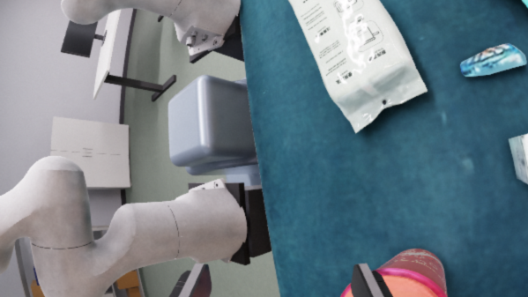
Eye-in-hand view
**To center the gripper on the long white package seen at (353, 63), go left or right? Return JSON.**
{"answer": "right"}

**remaining TCP advance to the long white package seen at (353, 63)? Give it in centimetres. Return JSON.**
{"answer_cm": 17}

**Is the target, the small blue package seen at (497, 60), left or right of where the fingers are? Return JSON.**
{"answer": "right"}

**How much lateral travel brings the tool tip in line with the spot at (298, 95)? Give it in centimetres. Return JSON. Positive means left.**
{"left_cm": -3}

**Looking down the gripper's axis, how far ahead of the tips is the small blue package seen at (497, 60)? Give it in centimetres. Return JSON.**
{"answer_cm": 9}

